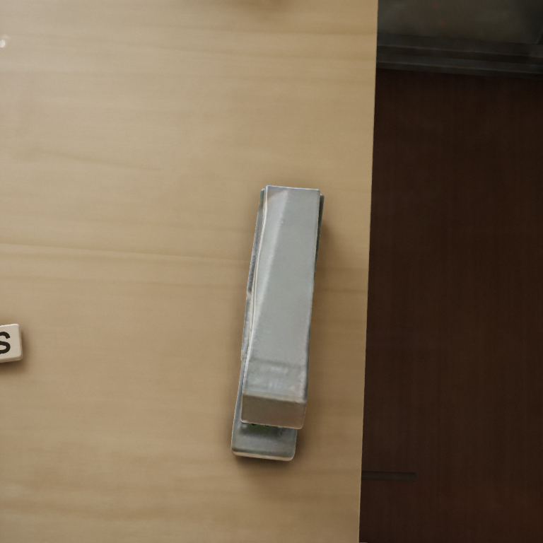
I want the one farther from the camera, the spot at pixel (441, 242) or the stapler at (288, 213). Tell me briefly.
That would be the spot at pixel (441, 242).
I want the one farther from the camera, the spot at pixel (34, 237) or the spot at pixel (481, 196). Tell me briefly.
That would be the spot at pixel (481, 196).
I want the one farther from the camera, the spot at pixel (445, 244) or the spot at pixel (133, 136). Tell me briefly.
That would be the spot at pixel (445, 244).
